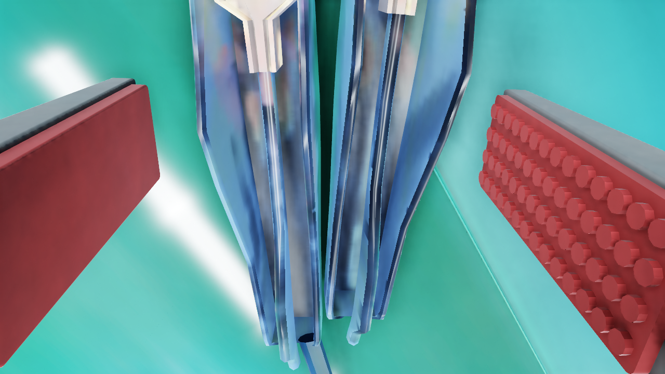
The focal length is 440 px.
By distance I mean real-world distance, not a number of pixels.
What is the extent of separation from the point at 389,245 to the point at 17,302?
87 millimetres

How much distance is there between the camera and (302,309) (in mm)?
143

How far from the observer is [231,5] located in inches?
3.73

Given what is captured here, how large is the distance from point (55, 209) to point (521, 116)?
0.08m

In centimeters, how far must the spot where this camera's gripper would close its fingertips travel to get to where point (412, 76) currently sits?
2.7

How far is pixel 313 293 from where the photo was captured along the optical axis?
0.410ft

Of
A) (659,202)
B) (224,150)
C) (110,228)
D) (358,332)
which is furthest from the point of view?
(358,332)

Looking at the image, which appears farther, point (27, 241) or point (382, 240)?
point (382, 240)

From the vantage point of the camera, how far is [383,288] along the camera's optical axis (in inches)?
4.99

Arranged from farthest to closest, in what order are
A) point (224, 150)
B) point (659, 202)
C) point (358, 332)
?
1. point (358, 332)
2. point (224, 150)
3. point (659, 202)

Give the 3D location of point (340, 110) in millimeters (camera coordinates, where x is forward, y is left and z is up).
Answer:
(97, -2, 17)

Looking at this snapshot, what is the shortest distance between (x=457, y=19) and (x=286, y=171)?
5.9 centimetres

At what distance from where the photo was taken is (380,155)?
0.11 m

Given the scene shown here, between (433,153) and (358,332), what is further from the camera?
(358,332)

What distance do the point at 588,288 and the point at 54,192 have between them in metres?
0.07

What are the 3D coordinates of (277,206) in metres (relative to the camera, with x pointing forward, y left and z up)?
(0.114, 0.014, -0.005)

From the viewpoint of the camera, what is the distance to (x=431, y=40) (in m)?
0.10

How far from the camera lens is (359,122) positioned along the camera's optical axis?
0.12m

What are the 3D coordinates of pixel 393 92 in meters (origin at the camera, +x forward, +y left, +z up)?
(0.102, -0.014, 0.022)

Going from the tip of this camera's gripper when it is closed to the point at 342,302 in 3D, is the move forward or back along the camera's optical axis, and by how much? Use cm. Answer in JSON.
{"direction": "forward", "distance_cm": 2.8}

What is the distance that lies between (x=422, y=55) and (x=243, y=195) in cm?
5.6

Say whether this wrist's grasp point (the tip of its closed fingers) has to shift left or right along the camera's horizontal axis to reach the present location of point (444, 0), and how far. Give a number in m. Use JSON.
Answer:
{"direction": "right", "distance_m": 0.026}

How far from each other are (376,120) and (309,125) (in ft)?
0.07

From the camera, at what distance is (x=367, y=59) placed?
0.356 ft

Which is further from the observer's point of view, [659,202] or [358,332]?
[358,332]

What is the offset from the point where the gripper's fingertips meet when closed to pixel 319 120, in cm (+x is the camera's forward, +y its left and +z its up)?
(0.8, 0.1, 0.3)

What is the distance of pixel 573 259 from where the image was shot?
63mm
